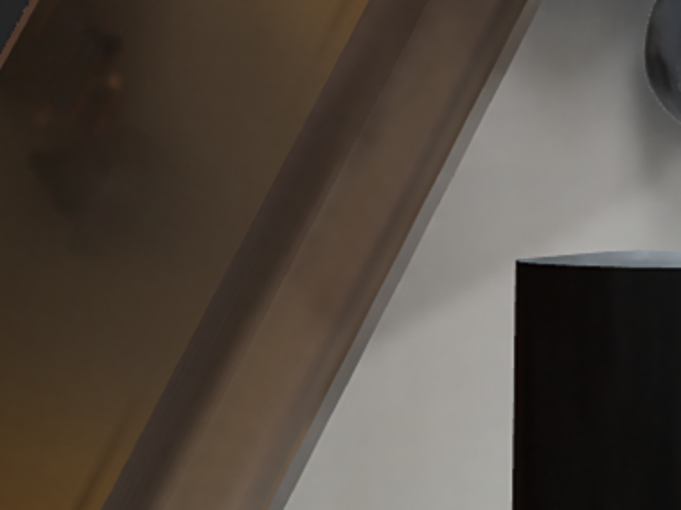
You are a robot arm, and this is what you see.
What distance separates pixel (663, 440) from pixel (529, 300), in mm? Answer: About 8mm.
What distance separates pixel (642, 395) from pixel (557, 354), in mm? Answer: About 4mm.
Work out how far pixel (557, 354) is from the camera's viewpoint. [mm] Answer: About 46mm.
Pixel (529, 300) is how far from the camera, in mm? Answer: About 48mm.
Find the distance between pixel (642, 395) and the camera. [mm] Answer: About 44mm.
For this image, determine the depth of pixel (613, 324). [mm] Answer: About 45mm.
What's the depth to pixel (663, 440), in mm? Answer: About 44mm.
